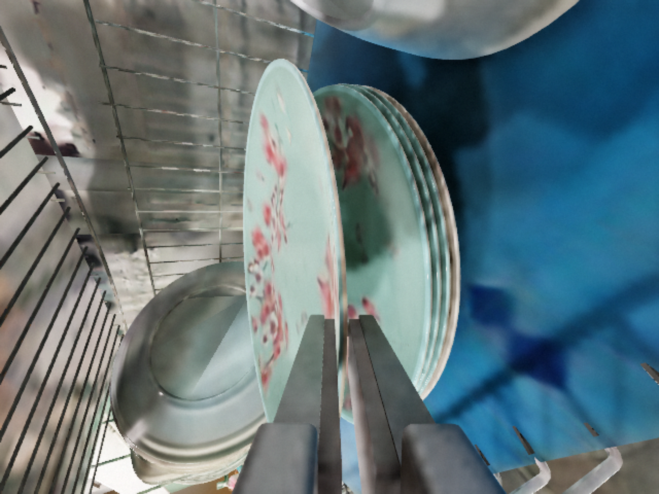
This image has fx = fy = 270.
the surface at (623, 205)/the surface at (471, 338) closer to camera: the surface at (623, 205)
nearer item, the surface at (590, 269) vs the surface at (392, 149): the surface at (590, 269)
camera range to the surface at (404, 157): 0.111 m
larger camera distance the surface at (285, 369) or the surface at (210, 423): the surface at (210, 423)
distance between the surface at (623, 205) and the surface at (210, 423): 0.327 m
